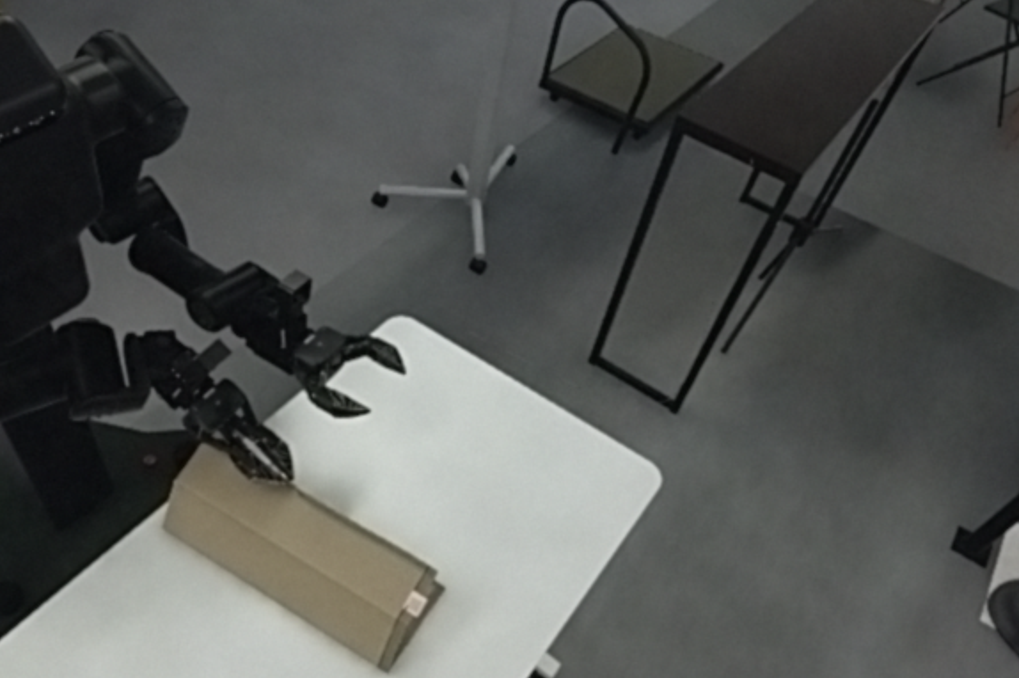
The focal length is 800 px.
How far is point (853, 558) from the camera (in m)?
2.258
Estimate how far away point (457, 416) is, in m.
1.422
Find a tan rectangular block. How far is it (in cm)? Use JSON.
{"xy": [334, 554], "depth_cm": 112.8}
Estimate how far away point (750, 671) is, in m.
2.009
